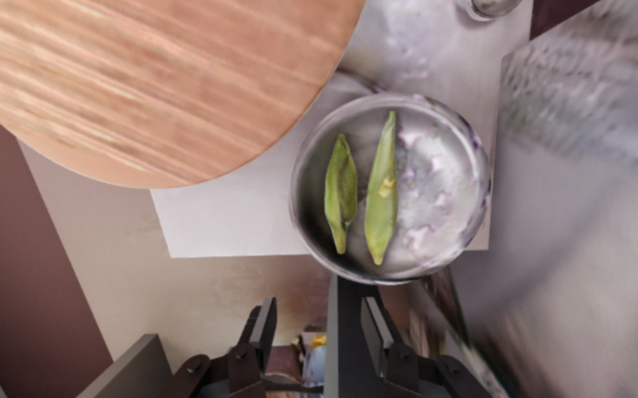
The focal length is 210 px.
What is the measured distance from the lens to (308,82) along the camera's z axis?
0.619 feet

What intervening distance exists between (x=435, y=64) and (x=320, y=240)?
30.8 centimetres

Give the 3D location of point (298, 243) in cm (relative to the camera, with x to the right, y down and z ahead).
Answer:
(-4.1, 8.5, 38.2)

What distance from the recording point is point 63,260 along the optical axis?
99.2 cm

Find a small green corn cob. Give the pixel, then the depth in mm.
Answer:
(342, 208), 301 mm

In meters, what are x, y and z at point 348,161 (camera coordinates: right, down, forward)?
(0.039, -0.051, 0.298)

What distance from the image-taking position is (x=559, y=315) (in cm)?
24.6

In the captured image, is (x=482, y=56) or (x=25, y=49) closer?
(x=25, y=49)

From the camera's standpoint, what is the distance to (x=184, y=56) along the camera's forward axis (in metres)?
0.19

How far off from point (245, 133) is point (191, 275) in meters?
0.98

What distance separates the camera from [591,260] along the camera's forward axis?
8.35 inches

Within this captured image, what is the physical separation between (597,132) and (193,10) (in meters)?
0.38

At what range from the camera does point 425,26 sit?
0.993ft

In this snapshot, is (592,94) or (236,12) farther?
(592,94)

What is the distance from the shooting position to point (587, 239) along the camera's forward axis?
21.5 centimetres

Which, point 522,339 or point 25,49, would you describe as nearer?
point 25,49

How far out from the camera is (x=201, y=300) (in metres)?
0.94

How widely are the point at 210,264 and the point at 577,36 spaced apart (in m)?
1.10
